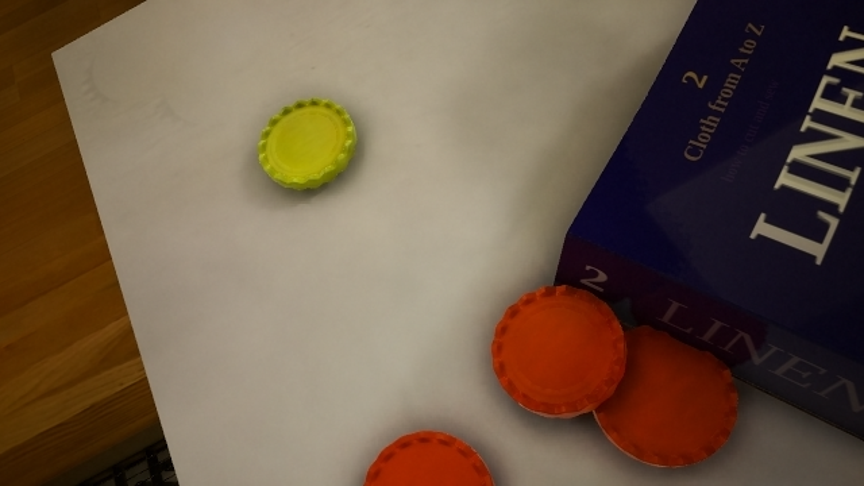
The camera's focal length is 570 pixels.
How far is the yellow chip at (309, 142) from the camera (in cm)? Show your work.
Real size ≈ 3.2 cm
Edges: (263, 166), (352, 121)
Size in pixels = √((352 − 263)² + (166 − 121)²) = 100 px
Depth = focal length × real size / size in pixels = 570 × 3.2 / 100 = 18.2 cm
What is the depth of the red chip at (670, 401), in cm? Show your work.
Real size ≈ 2.9 cm
Edges: (646, 462), (692, 347)
Size in pixels = √((692 − 646)² + (462 − 347)²) = 124 px
Depth = focal length × real size / size in pixels = 570 × 2.9 / 124 = 13.3 cm
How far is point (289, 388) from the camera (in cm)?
15.6
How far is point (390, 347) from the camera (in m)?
0.15
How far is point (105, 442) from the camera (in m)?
0.83
